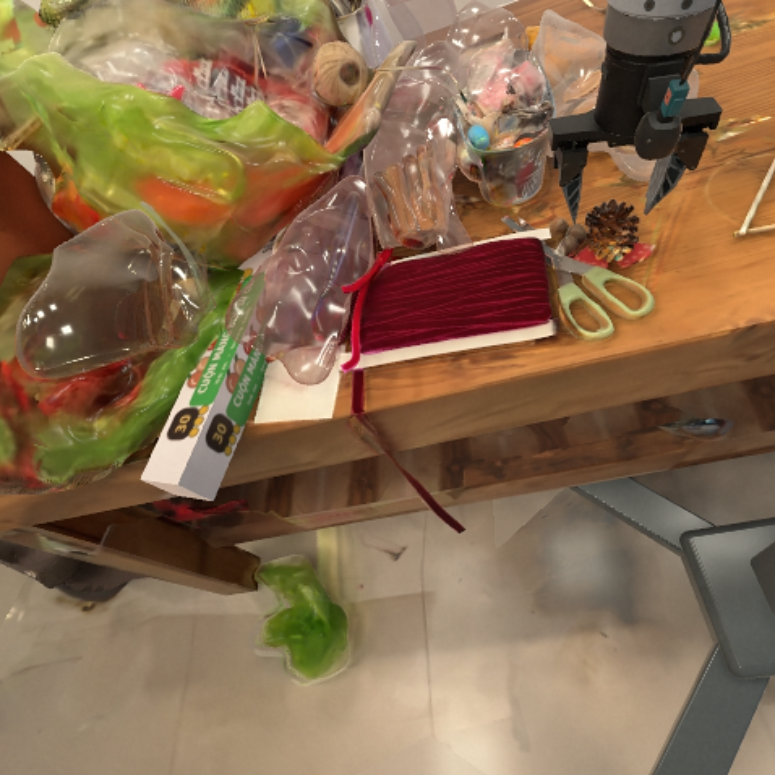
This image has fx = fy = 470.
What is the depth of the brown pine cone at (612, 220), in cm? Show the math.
Physical span ~ 6.2 cm
Edge pixels: (612, 199), (612, 259)
Apparent span = 259 - 199 = 60 px
Depth = focal length * physical span / apparent span = 470 * 6.2 / 60 = 48.6 cm
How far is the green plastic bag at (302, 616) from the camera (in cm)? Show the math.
Physical span ~ 19.8 cm
Edge pixels: (269, 616), (346, 616)
Apparent span = 346 - 269 = 77 px
Depth = focal length * physical span / apparent span = 470 * 19.8 / 77 = 120.9 cm
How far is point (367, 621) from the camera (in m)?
1.17
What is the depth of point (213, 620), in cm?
127.2
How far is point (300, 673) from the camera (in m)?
1.08
